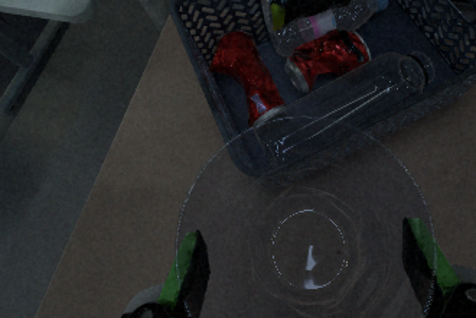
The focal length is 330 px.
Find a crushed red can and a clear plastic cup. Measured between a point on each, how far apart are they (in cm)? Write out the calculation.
Crushed red can: pixel (336, 59), depth ≈ 40.5 cm
Clear plastic cup: pixel (322, 213), depth ≈ 23.2 cm
Gap across the image ≈ 14.6 cm
Depth gap = 40.5 − 23.2 = 17.3 cm
Total distance = √(gap across the image² + depth gap²) = √(14.6² + 17.3²) = 22.6 cm
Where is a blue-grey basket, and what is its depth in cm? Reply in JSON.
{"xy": [398, 22], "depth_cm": 46.7}
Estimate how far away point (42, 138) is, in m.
1.404
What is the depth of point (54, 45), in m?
1.602
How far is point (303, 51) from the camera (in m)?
0.411
